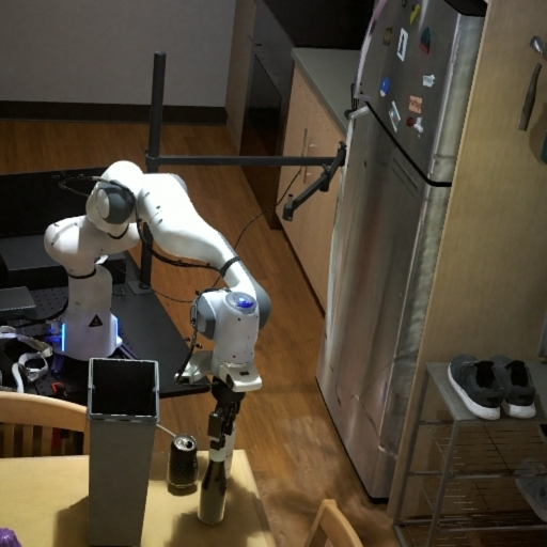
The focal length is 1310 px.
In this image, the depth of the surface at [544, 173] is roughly 377 cm.
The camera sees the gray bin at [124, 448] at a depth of 271 cm.
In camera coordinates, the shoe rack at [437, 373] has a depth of 390 cm.
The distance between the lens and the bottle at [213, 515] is 293 cm.
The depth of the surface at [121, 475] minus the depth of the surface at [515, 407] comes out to -97 cm.
